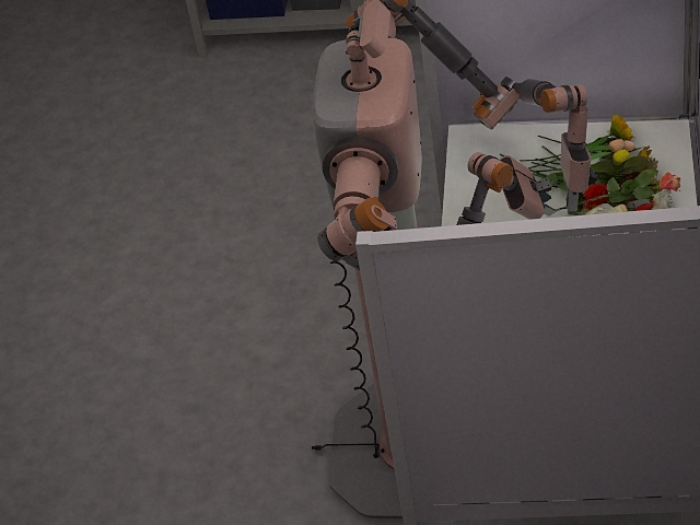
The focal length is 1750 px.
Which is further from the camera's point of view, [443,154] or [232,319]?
[232,319]

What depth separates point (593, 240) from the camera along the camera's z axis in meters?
3.252

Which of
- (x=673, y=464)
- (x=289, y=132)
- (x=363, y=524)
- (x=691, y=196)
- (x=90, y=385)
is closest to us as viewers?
(x=673, y=464)

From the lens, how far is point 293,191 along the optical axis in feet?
18.523

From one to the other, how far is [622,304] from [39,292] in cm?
257.1

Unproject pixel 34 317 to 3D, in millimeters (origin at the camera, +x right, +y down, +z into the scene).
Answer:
(-970, 170, 5383)

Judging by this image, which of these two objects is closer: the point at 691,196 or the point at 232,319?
the point at 691,196

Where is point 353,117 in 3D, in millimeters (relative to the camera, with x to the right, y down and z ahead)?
(8, -315, 3809)

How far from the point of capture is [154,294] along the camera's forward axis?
212.12 inches

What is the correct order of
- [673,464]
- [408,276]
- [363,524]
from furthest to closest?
[363,524], [673,464], [408,276]

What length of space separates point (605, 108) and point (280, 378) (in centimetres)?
123.4

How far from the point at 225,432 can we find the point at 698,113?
5.181 feet

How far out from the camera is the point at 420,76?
598.9 centimetres

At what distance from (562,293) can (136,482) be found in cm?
189.5

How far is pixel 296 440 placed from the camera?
16.072ft

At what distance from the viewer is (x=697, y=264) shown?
3.286m

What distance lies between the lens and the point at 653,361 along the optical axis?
136.74 inches

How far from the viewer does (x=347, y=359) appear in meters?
5.094

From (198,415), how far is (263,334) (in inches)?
13.60

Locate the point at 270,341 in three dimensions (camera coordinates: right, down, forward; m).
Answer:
(-0.235, 0.235, 5.183)

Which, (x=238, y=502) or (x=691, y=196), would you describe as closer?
(x=691, y=196)

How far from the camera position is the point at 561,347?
3454mm

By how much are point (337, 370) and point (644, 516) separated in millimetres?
1013
